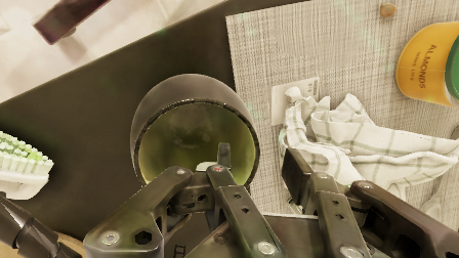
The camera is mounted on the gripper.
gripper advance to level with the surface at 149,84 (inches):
3.8
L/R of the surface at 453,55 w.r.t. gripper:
right
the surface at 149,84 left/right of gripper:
left
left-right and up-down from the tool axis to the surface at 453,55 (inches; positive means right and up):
7.0, 2.5
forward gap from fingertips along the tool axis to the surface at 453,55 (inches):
2.9
